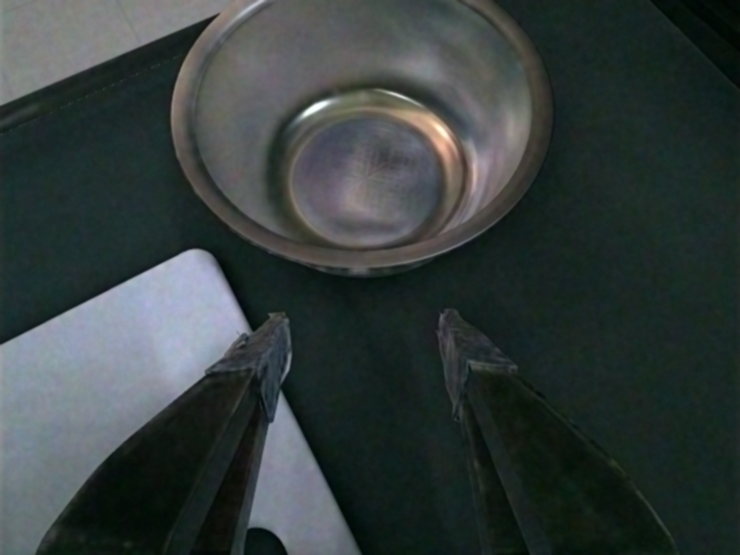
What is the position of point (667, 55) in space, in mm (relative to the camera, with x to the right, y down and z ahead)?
(141, -105, 220)

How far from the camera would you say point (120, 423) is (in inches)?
6.17

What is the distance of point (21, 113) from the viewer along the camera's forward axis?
214 mm

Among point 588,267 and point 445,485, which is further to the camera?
point 588,267

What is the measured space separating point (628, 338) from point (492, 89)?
10.6cm

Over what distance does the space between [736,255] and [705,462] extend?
82 mm

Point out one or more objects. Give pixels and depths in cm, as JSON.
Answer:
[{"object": "silver metal bowl", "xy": [279, 145], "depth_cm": 19.9}]

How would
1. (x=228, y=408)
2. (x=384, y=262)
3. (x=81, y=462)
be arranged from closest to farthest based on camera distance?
(x=228, y=408) → (x=384, y=262) → (x=81, y=462)

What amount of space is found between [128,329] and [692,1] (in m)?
0.296

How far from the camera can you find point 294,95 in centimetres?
19.9

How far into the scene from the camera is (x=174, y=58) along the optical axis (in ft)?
0.724

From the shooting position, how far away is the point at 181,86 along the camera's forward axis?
0.493 ft

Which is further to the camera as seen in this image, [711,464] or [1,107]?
[1,107]

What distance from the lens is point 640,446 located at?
15.9 cm

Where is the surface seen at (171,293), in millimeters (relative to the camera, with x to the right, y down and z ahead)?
(-74, 6, 173)

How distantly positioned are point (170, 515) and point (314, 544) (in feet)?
0.268

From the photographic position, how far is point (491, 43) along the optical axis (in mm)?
165

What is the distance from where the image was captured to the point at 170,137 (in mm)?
207
